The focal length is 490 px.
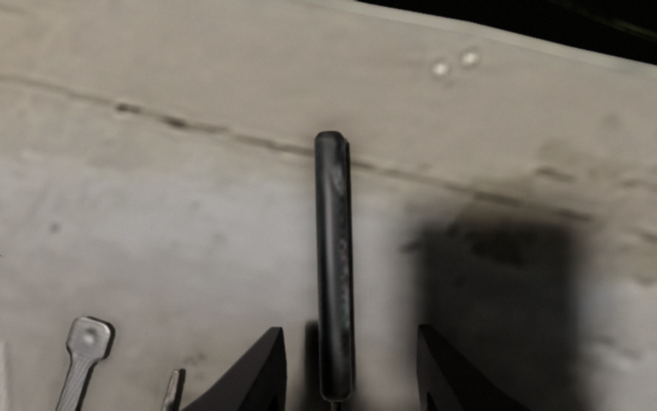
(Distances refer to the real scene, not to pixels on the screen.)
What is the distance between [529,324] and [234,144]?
0.100m

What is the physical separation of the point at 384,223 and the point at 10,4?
132mm

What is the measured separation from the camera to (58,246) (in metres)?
0.145

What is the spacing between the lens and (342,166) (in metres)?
0.134

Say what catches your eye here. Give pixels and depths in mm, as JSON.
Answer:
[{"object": "black screwdriver", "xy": [332, 261], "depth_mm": 132}]

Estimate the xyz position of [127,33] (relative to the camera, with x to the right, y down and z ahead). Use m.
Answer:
(-0.061, -0.052, 0.147)

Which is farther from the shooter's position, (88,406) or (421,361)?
(88,406)

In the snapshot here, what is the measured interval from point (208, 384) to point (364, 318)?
0.162 ft

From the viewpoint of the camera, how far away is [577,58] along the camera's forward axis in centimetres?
14.0

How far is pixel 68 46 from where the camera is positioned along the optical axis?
0.148 metres

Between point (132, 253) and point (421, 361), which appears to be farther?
point (132, 253)

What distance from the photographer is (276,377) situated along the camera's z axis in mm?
101

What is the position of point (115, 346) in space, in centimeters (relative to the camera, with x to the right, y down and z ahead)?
(-6.3, 4.2, 14.3)

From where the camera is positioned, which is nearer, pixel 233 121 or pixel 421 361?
pixel 421 361

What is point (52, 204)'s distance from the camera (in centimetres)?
14.6

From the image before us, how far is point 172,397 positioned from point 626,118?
152mm

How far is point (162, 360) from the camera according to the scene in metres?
0.143

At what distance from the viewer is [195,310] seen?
0.143 metres
